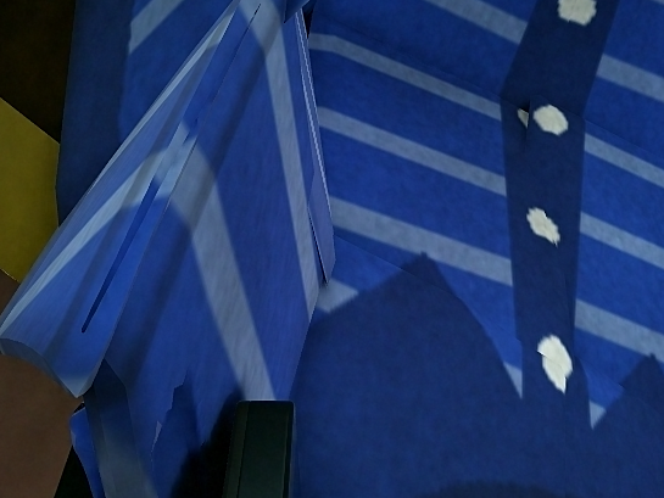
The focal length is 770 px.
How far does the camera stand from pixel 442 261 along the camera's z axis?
162mm

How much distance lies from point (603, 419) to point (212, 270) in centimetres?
11.0

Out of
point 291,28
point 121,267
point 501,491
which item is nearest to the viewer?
point 121,267

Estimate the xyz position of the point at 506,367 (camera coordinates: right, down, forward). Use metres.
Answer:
(0.034, 0.023, 0.151)

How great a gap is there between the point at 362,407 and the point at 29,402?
0.333 ft

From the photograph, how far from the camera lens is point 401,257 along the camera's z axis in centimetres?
15.7

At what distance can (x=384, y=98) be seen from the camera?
183mm

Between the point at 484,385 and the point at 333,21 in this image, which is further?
the point at 333,21

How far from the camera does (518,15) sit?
203 millimetres

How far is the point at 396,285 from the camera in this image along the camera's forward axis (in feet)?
0.48

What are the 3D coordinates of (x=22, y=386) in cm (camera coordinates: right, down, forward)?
(-7.6, 3.4, 19.0)

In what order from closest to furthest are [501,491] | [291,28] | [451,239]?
[291,28]
[501,491]
[451,239]

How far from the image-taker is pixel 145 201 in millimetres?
68

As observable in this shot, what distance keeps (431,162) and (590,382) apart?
0.197ft

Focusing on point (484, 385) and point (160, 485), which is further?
point (484, 385)

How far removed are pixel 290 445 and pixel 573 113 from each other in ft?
0.50

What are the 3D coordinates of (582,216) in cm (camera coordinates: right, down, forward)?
(6.2, -0.8, 18.9)

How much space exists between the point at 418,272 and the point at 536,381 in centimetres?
3.2

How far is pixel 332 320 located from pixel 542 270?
0.202 ft

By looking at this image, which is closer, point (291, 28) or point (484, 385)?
point (291, 28)

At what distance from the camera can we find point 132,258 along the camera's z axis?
0.208ft

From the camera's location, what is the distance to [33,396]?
0.626 ft

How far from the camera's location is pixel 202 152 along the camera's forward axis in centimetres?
7.6
